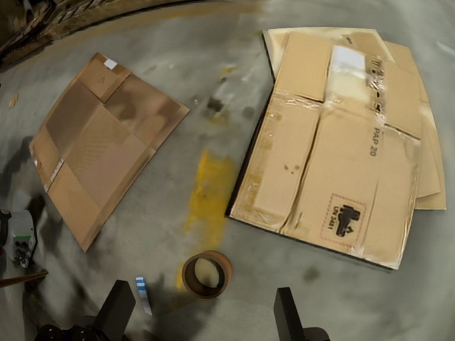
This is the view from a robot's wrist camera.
Seen from the wrist camera, the flattened cardboard sheet seen at [327, 182] is offset from the fingertips by 8 inches right.
You point straight at the utility knife after moving 7 inches left and 11 inches down.
The planar move that aligns the end effector with the surface at [265, 312] is 4 inches right and 11 inches down.
The approach depth from the fingertips to the flattened cardboard sheet seen at [327, 182] is about 11 inches.
In this image, the surface at [384, 167] sits on the gripper's right.
